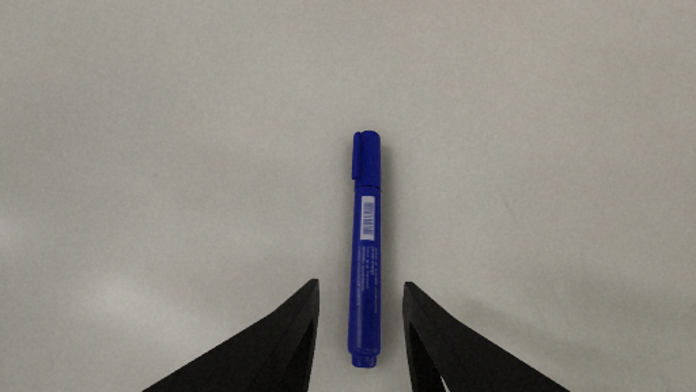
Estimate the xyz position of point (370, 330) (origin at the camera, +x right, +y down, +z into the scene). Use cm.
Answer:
(1.1, 6.4, 13.2)

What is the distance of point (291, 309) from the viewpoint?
77 millimetres

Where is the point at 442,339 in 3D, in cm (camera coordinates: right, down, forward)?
(2.1, 3.3, 6.3)

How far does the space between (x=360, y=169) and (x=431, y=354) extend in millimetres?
114

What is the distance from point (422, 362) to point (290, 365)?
42mm

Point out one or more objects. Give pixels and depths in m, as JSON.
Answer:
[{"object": "blue marker", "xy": [367, 294], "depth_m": 0.139}]

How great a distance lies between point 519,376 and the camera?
1.96 inches

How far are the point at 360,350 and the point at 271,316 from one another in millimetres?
74

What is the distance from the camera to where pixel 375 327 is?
134 mm

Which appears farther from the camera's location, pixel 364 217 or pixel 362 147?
pixel 362 147

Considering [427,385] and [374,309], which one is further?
[374,309]

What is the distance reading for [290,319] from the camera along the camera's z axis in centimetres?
7.1

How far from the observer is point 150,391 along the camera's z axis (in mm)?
44

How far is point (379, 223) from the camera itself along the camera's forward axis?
0.518ft

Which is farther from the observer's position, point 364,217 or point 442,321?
point 364,217

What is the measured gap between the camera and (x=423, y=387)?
84mm

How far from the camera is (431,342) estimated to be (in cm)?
7.1

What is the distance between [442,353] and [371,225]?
93 millimetres
